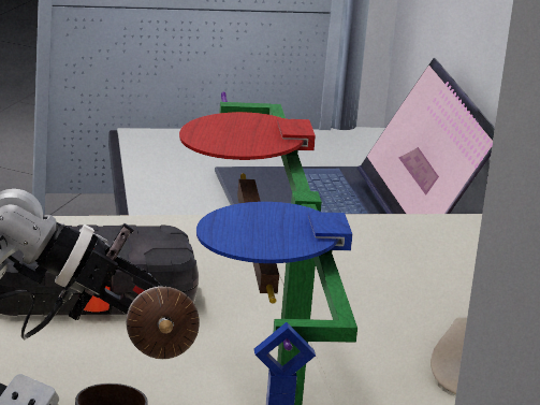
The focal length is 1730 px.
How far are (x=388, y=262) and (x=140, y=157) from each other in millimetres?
802

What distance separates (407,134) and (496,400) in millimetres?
1869

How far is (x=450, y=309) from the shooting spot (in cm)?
218.8

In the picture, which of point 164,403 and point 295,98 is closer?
point 164,403

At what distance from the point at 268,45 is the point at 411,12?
0.30m

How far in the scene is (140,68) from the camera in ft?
10.12

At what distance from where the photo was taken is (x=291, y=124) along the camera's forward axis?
180.6 cm

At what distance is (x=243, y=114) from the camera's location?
184.7 cm

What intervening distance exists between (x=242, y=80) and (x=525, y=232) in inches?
85.31

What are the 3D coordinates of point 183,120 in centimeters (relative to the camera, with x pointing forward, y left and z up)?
(313.8, 15.8, 14.8)

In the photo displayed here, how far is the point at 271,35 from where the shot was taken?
310.7 centimetres

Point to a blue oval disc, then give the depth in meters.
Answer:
[287,226], 1.575 meters

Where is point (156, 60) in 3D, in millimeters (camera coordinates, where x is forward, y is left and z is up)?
(3084, 203, 252)

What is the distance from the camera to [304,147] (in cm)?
178.3

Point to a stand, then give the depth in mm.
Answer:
(302, 290), 1719 mm

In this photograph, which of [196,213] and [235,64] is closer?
[196,213]

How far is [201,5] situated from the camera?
10.039ft

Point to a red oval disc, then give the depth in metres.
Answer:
(201, 139), 1.776 metres

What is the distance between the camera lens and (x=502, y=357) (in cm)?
102.2

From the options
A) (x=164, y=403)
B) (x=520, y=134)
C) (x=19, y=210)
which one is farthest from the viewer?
(x=164, y=403)
